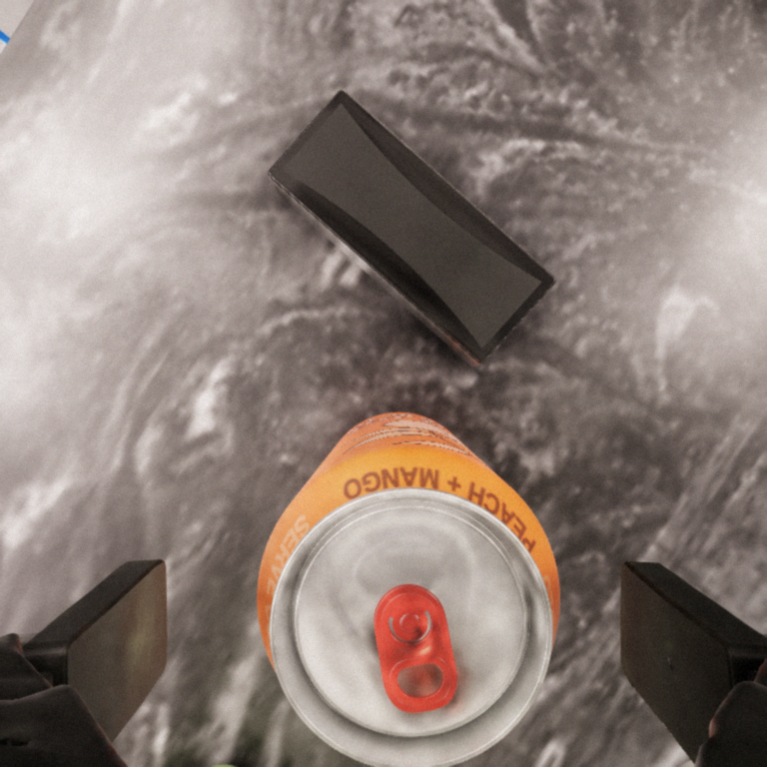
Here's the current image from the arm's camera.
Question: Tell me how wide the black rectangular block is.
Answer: ~4.9 cm

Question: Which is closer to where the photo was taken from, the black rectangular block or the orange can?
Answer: the orange can

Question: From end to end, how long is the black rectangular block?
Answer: ~11.6 cm

